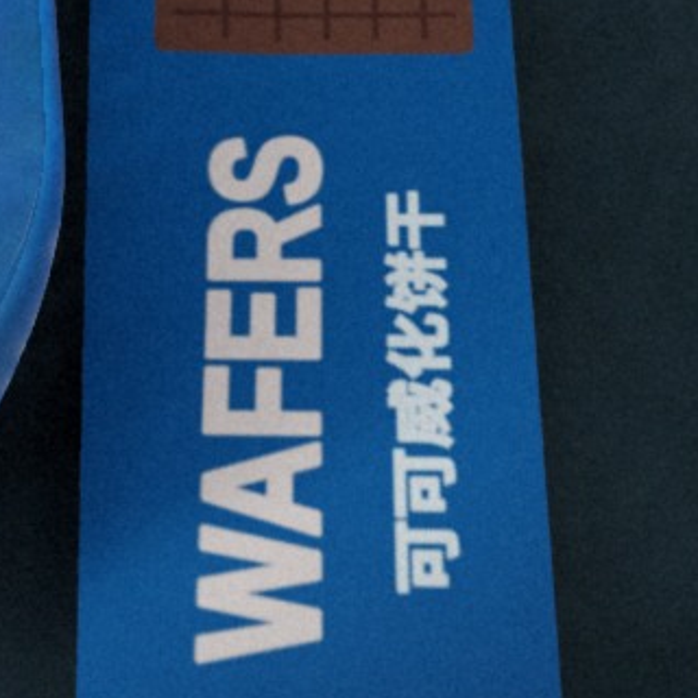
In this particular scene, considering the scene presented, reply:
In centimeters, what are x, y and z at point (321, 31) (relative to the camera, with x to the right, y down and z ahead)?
(-0.3, -3.6, 16.5)

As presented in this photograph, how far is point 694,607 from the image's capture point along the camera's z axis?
0.633ft

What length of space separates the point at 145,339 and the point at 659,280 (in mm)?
89

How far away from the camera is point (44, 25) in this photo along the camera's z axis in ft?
0.339

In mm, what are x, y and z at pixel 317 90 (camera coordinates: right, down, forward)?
(-4, -29, 162)

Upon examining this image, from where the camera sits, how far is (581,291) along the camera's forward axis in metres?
0.209

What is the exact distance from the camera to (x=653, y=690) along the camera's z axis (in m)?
0.189

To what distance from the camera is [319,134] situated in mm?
160

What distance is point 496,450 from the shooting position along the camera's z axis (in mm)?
145

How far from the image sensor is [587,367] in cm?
20.5

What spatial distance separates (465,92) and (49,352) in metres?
0.074

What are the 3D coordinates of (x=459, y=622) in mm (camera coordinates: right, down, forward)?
(10, 25, 138)

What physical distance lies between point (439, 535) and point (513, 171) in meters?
0.041

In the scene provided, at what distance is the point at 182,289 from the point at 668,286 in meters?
0.086

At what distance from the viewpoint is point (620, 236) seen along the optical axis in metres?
0.213

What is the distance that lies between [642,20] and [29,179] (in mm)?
152

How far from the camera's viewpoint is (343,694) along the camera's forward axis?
0.445 ft

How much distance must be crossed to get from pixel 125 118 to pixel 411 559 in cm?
5.8
